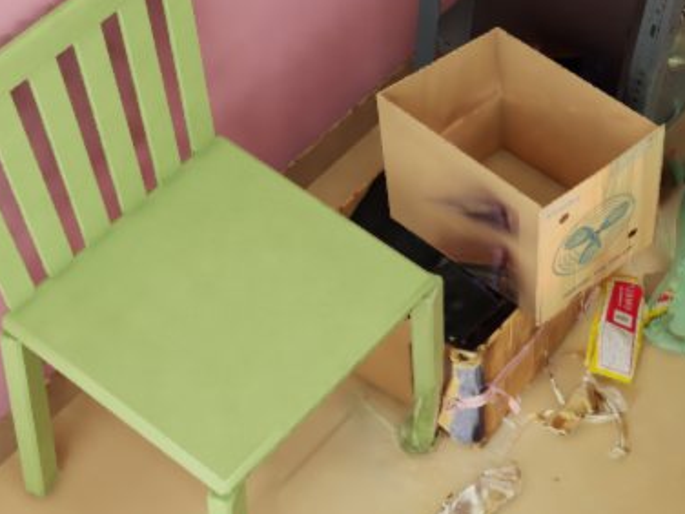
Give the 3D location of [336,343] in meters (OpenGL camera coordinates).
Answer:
(-0.008, -0.113, -2.133)

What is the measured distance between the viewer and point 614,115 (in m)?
2.305

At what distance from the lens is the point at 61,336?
2.133 m

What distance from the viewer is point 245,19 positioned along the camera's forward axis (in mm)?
2388

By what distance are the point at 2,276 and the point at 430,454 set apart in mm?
777

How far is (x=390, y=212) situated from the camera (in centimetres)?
254.5

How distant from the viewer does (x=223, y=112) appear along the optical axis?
8.161 ft

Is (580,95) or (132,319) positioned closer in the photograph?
(132,319)

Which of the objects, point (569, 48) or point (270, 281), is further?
point (569, 48)

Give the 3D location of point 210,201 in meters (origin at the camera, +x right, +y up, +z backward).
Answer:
(-0.184, 0.077, -2.271)

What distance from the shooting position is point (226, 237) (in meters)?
2.234

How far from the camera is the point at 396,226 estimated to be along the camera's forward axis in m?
2.572

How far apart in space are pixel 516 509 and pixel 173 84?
82.8 cm

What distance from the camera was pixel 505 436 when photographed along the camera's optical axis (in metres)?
2.568

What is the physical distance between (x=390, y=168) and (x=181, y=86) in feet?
1.220

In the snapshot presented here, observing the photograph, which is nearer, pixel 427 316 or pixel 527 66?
pixel 427 316

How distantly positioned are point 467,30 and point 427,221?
1.329 feet
